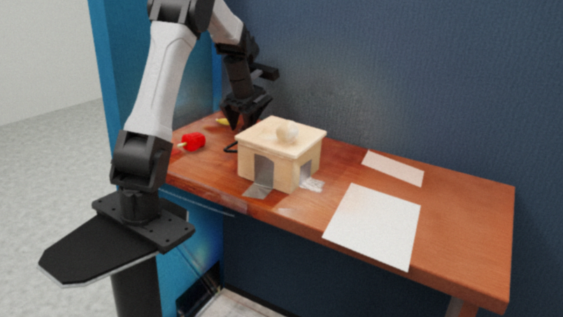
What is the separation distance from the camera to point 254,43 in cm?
103.8

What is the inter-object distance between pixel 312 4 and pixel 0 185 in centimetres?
211.3

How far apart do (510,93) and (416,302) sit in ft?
2.24

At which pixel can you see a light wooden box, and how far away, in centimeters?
(287, 173), 82.9 centimeters

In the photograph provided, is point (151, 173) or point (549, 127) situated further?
point (549, 127)

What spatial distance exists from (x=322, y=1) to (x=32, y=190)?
1.98m

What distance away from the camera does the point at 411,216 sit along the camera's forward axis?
0.80 meters

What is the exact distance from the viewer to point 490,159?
3.094 ft

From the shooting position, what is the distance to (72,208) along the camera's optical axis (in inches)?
81.97

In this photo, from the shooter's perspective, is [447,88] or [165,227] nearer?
[165,227]

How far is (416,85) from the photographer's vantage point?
963 mm

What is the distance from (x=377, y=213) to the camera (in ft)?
2.63

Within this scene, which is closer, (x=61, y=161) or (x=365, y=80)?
(x=365, y=80)

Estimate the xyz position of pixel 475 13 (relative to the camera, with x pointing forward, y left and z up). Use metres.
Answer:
(0.846, -0.420, 0.313)

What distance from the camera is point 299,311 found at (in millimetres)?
1470

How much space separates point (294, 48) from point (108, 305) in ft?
3.93

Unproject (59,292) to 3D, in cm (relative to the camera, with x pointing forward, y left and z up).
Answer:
(157.8, 86.8, -52.7)

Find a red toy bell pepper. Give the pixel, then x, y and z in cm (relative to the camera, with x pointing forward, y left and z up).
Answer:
(193, 143), at (98.1, 21.6, 3.6)

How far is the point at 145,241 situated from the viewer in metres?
0.66
